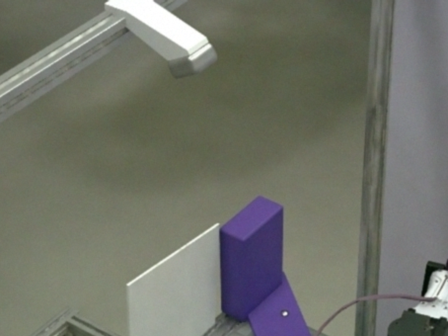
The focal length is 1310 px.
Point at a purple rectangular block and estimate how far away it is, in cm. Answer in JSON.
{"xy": [239, 241], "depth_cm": 240.4}
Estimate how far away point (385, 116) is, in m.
2.168
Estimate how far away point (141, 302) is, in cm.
228.5
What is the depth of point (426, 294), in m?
1.923
